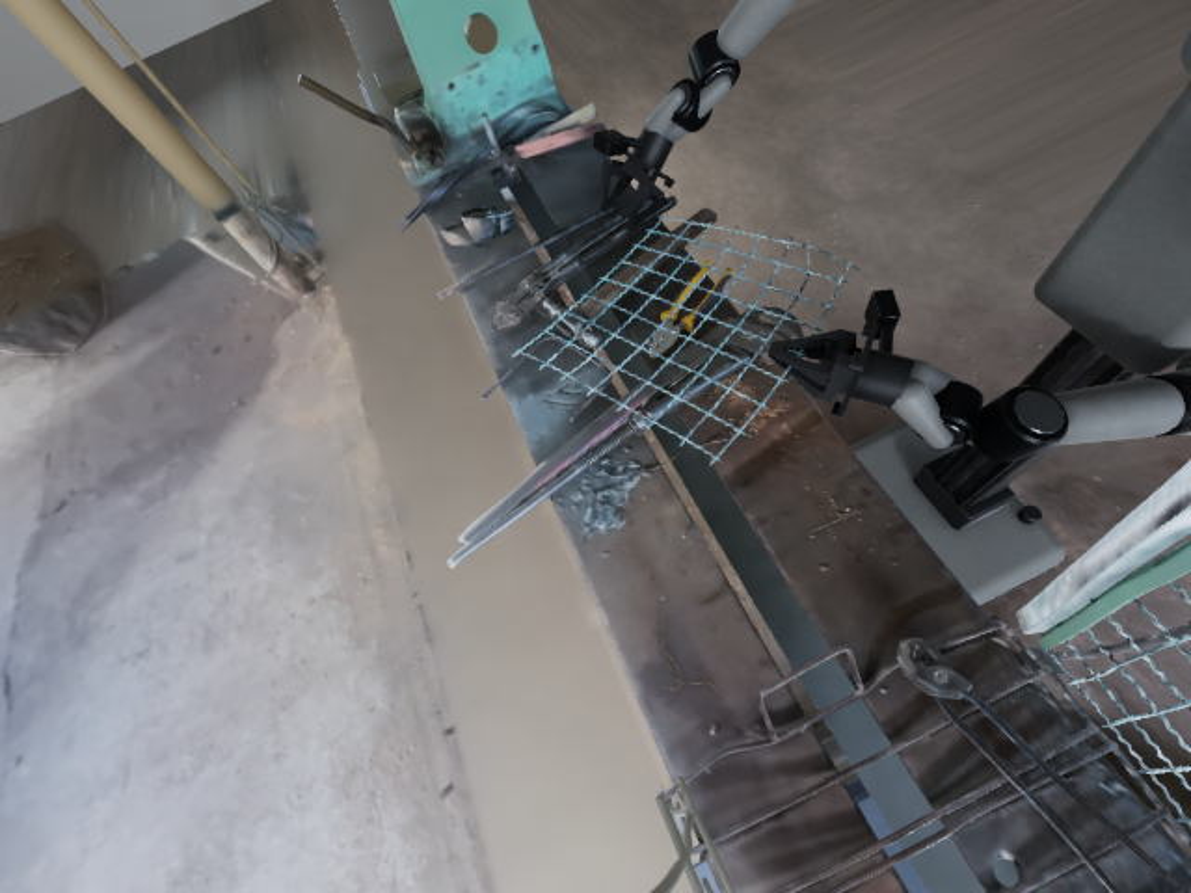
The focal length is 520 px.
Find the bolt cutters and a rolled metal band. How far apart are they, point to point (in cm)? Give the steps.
Bolt cutters: at (503, 320), depth ≈ 87.0 cm
Rolled metal band: at (488, 222), depth ≈ 95.2 cm
Offset across the image ≈ 20.4 cm
Depth offset = 95.2 − 87.0 = 8.2 cm
Distance = √(offset across the image² + depth offset²) = √(20.4² + 8.2²) = 22.0 cm
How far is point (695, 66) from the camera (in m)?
0.761
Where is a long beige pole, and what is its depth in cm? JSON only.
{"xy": [146, 123], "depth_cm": 174.0}
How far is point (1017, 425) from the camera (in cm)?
50.6
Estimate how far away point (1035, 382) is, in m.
0.864
